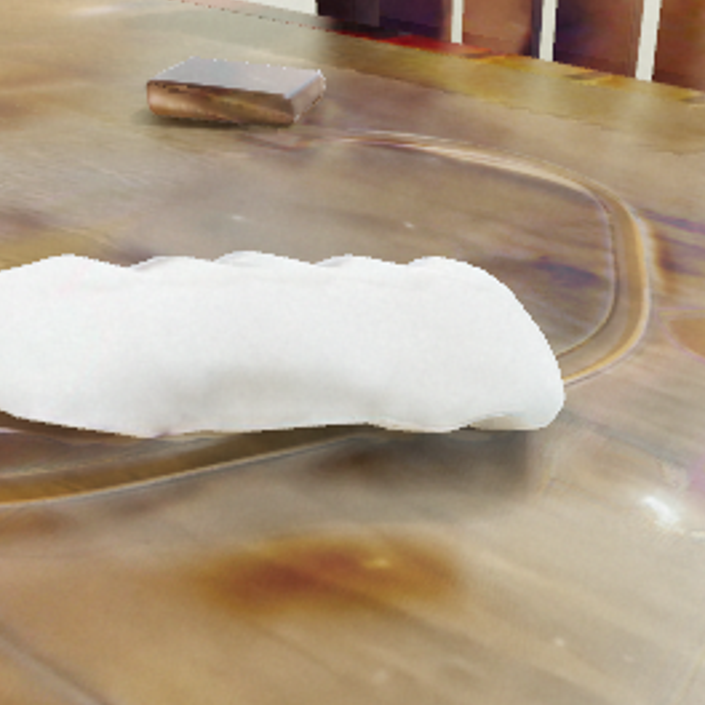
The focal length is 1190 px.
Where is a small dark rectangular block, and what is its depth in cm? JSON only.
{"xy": [260, 92], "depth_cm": 70.3}
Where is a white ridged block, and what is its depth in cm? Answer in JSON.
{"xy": [279, 329], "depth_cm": 37.2}
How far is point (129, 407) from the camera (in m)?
0.357
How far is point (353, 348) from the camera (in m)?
0.373
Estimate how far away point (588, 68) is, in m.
0.876
